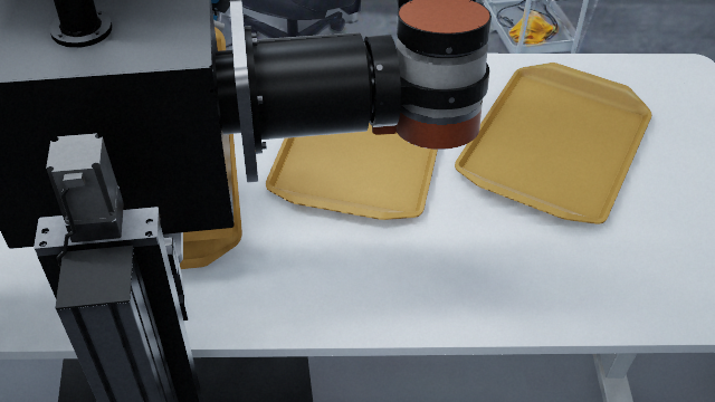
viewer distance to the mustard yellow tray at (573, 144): 1633 mm.
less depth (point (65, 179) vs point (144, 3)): Point (65, 179).
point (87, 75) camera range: 884 mm.
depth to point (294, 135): 1041 mm.
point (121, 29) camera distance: 944 mm.
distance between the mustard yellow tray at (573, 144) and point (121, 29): 1009 mm.
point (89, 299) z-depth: 869 mm.
